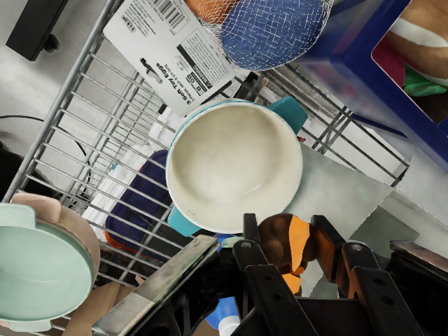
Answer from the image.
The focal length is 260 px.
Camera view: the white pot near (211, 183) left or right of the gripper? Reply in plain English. In the photo, the white pot near (211, 183) is found to the left of the gripper.
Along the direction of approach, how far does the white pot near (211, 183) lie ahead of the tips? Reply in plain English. For the fingertips to be even with the white pot near (211, 183), the arm must advance 13.2 centimeters.
